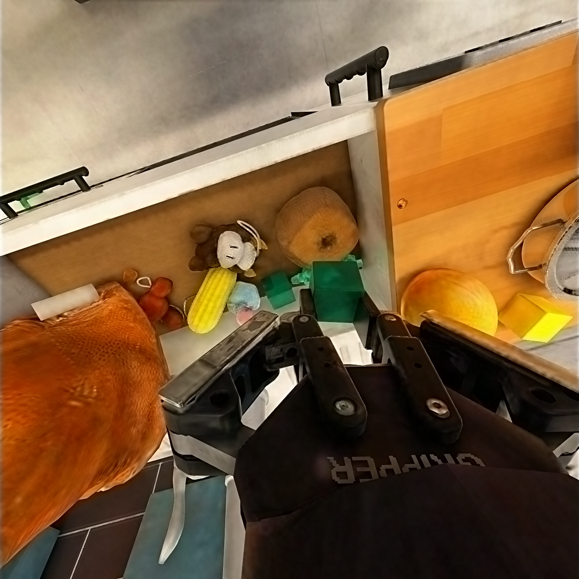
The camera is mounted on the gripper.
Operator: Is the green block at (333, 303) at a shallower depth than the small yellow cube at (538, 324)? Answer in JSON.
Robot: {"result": true}
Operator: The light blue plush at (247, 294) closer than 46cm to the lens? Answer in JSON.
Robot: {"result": true}
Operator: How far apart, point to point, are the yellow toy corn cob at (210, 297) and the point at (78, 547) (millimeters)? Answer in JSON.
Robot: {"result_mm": 284}
